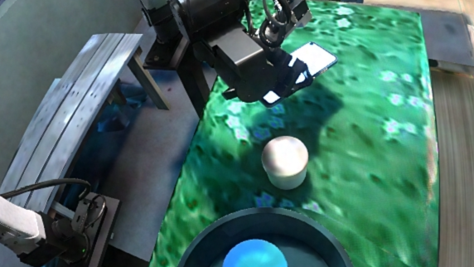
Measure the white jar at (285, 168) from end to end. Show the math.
Real size ≈ 9.3 cm
Endpoints: (285, 135), (285, 189)
Size in pixels = 189 − 135 = 54 px
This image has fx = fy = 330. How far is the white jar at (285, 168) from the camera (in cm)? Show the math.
Distance = focal length × real size / size in pixels = 330 × 9.3 / 54 = 56.8 cm
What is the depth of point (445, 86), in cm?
84.3
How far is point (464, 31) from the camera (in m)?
1.579
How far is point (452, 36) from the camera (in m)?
1.562
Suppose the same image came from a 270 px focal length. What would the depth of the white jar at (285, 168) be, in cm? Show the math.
Distance = focal length × real size / size in pixels = 270 × 9.3 / 54 = 46.5 cm
